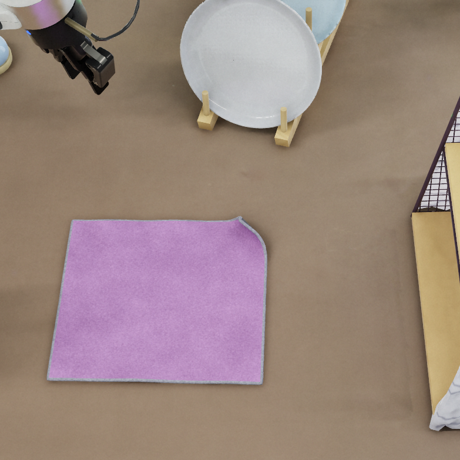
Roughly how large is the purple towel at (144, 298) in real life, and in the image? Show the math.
Real size ≈ 24.4 cm
Endpoints: (59, 296), (266, 301)
Size in the image = √((266 − 59)² + (301 − 296)²) = 207 px
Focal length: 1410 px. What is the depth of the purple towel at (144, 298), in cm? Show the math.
Distance from the camera = focal length × real size ÷ size in the image = 1410 × 24.4 ÷ 207 = 166.2 cm
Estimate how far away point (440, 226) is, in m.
1.697
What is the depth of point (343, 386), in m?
1.580
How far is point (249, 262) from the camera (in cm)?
168.6
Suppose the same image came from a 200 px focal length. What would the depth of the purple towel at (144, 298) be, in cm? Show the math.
Distance from the camera = focal length × real size ÷ size in the image = 200 × 24.4 ÷ 207 = 23.6 cm
